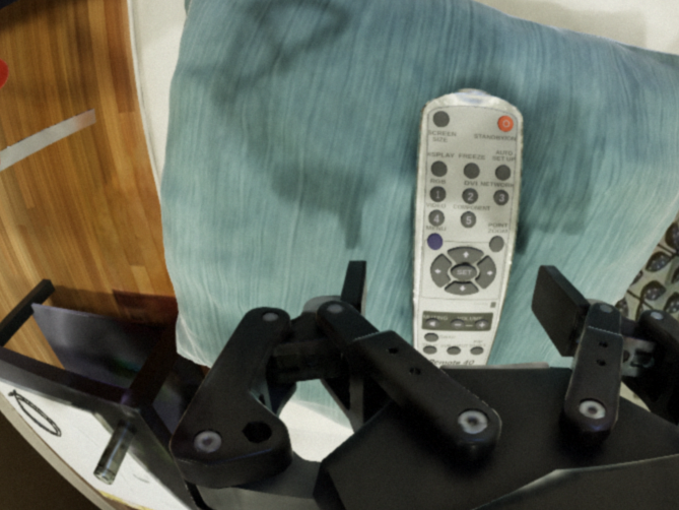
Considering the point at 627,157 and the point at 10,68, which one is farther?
the point at 10,68

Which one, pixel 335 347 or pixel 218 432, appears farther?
pixel 335 347

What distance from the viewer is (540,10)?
9.17 inches

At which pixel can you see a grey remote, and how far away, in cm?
(456,218), 16.5 cm

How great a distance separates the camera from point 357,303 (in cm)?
12.3

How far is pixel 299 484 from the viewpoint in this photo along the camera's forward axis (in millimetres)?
68

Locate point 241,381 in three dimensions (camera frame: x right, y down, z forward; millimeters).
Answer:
(-22, 28, 84)

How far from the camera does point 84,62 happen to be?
31.04 inches

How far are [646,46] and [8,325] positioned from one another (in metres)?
1.70

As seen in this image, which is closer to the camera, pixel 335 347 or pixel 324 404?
pixel 335 347

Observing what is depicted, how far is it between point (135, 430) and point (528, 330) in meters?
0.98

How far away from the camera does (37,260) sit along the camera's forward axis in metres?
1.22

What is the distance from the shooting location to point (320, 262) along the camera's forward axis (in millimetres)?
193

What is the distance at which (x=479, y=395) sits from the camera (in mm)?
80

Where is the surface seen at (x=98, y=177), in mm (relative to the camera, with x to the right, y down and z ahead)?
(-687, -209, 966)

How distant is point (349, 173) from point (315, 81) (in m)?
0.05

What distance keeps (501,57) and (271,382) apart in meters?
0.17

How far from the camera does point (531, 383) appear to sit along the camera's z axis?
83 millimetres
